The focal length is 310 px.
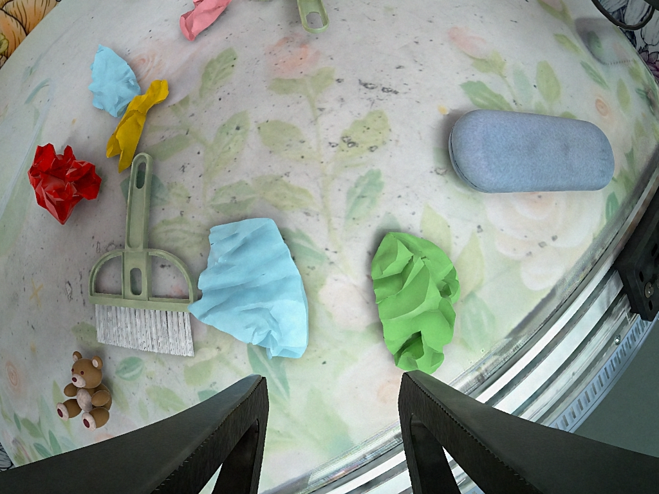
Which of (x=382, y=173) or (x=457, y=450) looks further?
(x=382, y=173)

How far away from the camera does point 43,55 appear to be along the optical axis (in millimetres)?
227

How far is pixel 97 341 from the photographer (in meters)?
0.207

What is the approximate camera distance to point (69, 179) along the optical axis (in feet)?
0.567

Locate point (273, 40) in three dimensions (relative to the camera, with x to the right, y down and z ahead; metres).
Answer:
(-0.047, -0.174, 0.218)

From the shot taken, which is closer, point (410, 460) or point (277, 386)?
point (410, 460)

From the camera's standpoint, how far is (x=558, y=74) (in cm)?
21.3

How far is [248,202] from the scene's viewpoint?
0.690 ft

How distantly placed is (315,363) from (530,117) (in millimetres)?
236

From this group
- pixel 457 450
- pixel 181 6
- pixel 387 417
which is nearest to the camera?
pixel 457 450

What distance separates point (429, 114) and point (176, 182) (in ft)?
0.655

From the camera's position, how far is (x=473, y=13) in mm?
218

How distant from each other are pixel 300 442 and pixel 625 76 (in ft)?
1.752

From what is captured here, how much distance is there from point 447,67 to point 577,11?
0.269 m

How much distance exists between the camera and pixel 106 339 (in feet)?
0.656

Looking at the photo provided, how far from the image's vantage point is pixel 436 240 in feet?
0.679

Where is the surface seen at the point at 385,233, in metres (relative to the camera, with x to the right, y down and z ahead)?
(0.038, -0.009, 0.208)
